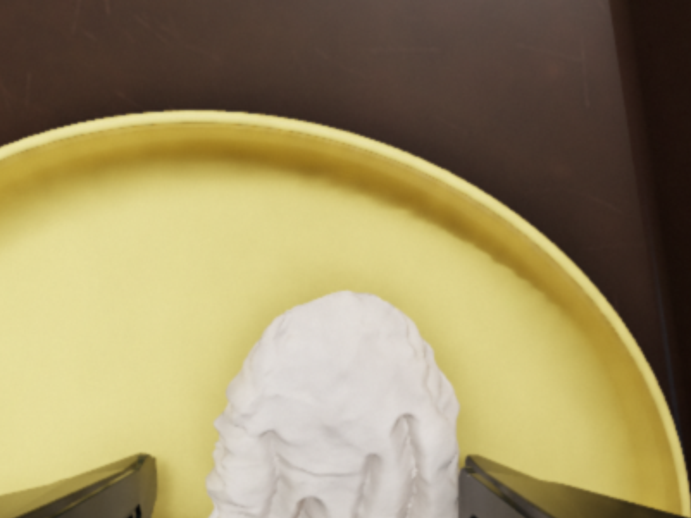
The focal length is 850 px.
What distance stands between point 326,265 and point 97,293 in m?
0.047

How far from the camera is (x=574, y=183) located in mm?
167

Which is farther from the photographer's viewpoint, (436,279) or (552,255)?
(436,279)

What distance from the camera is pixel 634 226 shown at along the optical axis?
16.9cm

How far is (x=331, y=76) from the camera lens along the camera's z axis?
0.161 metres

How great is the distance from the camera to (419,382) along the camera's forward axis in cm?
16.3

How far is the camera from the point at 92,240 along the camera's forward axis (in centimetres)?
16.7

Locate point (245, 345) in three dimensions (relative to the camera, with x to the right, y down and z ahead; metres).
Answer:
(-0.021, 0.018, 0.173)

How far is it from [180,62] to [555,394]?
10.1 centimetres

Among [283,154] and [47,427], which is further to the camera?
[47,427]

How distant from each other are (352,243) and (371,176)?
15mm

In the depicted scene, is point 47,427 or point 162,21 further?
point 47,427

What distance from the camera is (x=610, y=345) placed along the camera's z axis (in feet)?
0.518

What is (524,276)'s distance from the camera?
16.4 centimetres

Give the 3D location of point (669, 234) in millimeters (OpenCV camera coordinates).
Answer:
(63, -5, 167)

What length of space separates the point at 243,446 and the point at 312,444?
0.013 metres

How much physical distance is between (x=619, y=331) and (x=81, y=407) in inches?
4.30

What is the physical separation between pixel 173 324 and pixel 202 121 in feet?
0.163

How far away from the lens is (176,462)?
0.595 ft

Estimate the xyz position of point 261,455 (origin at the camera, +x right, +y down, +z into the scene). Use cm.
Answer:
(-1.6, 3.8, 16.5)

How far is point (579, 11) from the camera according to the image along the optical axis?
0.158 meters
